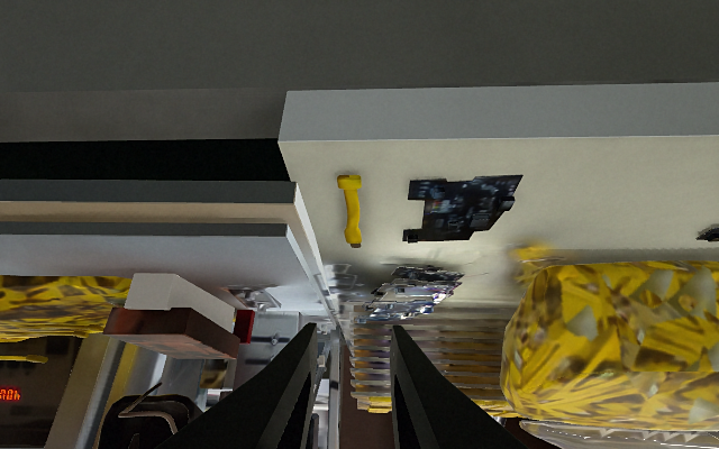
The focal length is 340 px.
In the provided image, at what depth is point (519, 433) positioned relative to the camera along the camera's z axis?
76.9 cm

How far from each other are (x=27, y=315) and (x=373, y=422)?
72.7 centimetres

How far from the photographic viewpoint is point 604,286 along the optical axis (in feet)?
0.696

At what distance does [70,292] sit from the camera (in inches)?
8.76

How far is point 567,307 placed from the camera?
0.212 m

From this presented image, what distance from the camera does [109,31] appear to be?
0.578 feet

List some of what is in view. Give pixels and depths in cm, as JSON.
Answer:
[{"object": "reddish-brown rectangular block", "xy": [140, 330], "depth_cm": 19.4}, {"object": "black circuit board", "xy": [473, 209], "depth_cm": 17.3}, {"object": "yellow flat cable", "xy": [352, 225], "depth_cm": 18.1}]

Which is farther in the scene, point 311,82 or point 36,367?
point 36,367

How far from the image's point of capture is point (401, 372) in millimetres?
87

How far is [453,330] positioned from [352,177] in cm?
21.6

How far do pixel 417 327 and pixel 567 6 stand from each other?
25.2cm

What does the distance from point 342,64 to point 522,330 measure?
200 millimetres

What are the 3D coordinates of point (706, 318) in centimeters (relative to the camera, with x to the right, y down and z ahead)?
(20.9, 5.7, 20.4)

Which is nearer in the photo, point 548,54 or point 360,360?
point 548,54

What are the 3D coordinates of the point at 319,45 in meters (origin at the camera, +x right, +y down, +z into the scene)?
(-0.019, -0.087, 0.164)

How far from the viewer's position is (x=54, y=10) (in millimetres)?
189

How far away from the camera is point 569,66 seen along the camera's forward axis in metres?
0.149

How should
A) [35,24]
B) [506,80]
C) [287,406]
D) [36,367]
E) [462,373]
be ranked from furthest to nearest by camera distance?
[36,367]
[462,373]
[35,24]
[506,80]
[287,406]
